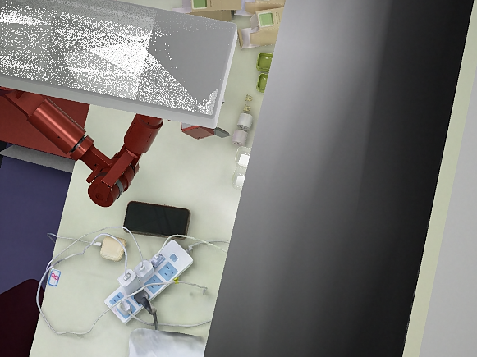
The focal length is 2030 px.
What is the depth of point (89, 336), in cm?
452.9
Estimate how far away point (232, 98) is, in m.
4.692
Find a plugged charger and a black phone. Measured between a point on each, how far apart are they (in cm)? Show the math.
Plugged charger: at (126, 283), depth ~ 447.5 cm
Black phone: at (148, 217), depth ~ 459.4 cm
Gap in the image plane ~ 14.7 cm
Depth gap = 459.4 - 447.5 = 11.9 cm
Total distance = sqrt(gap in the image plane**2 + depth gap**2) = sqrt(14.7**2 + 11.9**2) = 18.9 cm
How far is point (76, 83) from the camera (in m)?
2.529
